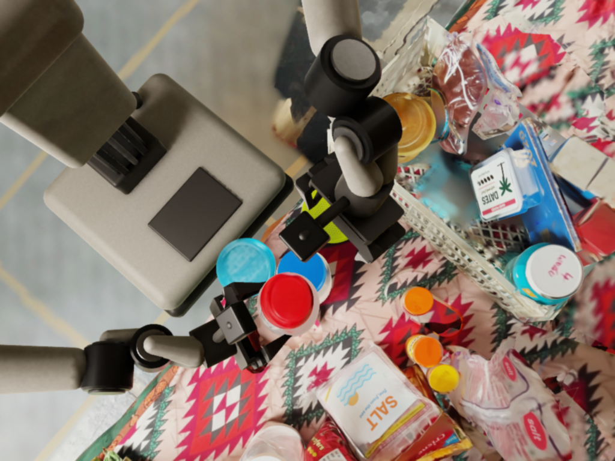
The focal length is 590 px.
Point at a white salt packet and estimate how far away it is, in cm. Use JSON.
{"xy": [360, 414], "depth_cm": 100.0}
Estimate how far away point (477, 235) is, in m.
1.111
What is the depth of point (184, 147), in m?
1.530
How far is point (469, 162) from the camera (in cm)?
113.8
